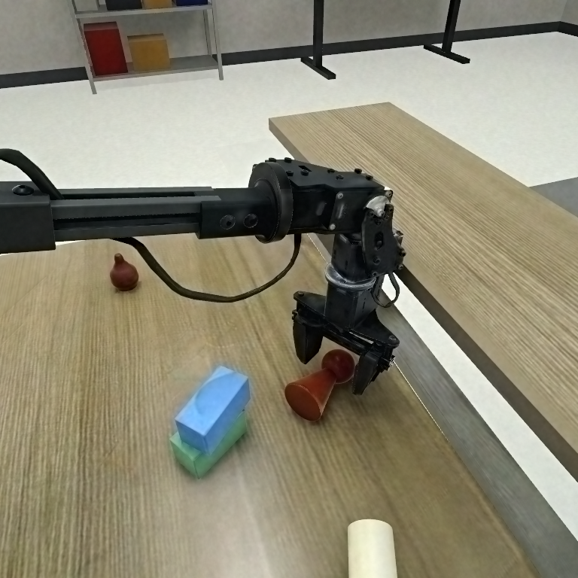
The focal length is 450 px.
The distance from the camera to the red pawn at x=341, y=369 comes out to 41.0 centimetres.
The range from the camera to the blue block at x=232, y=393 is 35.0 centimetres.
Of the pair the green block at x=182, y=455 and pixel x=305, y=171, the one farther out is the green block at x=182, y=455.
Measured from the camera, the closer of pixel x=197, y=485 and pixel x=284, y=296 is pixel x=197, y=485.
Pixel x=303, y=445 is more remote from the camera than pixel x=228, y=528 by 5.1 centimetres.
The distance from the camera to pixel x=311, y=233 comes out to 64.5 centimetres.
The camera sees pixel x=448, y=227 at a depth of 39.2 centimetres.
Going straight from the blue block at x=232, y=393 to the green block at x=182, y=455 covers 6.2 centimetres.
